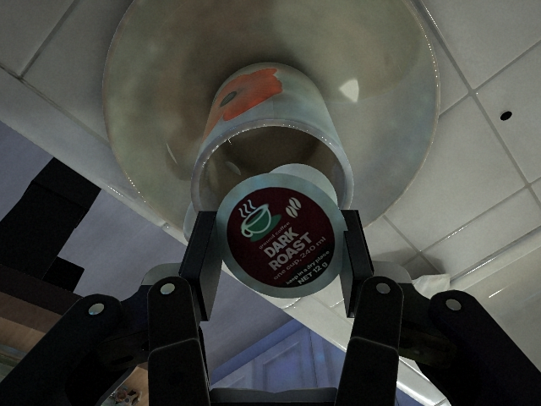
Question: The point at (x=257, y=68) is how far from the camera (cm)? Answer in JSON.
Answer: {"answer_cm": 23.6}

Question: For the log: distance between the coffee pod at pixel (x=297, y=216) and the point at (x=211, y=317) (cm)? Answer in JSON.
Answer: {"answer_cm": 176.4}

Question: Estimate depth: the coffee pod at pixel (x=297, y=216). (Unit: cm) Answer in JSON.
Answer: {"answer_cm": 13.4}

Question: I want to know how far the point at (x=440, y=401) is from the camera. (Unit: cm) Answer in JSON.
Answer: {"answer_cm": 52.4}

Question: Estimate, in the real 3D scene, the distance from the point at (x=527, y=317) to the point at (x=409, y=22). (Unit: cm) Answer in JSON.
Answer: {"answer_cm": 65.1}

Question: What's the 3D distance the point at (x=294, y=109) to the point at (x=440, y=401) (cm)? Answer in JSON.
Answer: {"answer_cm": 52.7}

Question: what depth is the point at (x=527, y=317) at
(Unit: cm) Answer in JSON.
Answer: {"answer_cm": 65.0}

